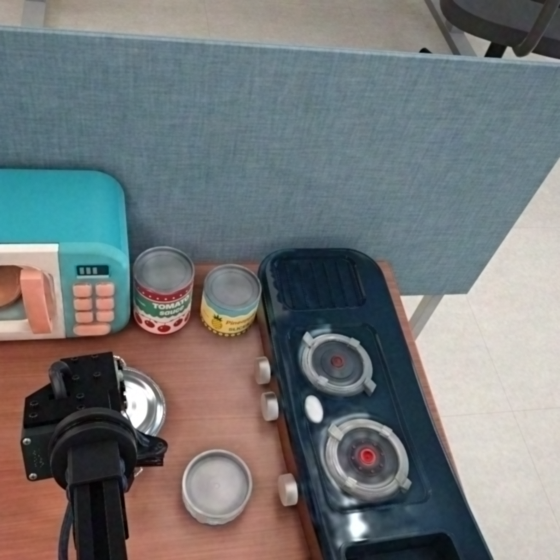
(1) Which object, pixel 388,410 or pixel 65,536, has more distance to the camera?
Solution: Between pixel 388,410 and pixel 65,536, the object deeper in the scene is pixel 388,410.
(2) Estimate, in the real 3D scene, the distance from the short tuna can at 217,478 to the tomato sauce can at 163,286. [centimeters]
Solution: In the real scene, the short tuna can at 217,478 and the tomato sauce can at 163,286 are separated by 20.3 cm, point to point.
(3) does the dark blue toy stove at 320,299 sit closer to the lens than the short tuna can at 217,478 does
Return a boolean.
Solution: False
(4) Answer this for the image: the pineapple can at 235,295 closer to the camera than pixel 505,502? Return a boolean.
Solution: True
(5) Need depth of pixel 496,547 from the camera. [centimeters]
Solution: The picture puts pixel 496,547 at a depth of 134.3 cm.
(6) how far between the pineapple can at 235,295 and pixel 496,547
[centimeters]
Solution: The distance of the pineapple can at 235,295 from pixel 496,547 is about 97.4 cm.
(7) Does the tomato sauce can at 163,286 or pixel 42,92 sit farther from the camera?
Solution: For the tomato sauce can at 163,286 versus pixel 42,92, the deeper object is the tomato sauce can at 163,286.
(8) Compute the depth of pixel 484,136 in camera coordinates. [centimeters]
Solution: Pixel 484,136 is at a depth of 71.8 cm.
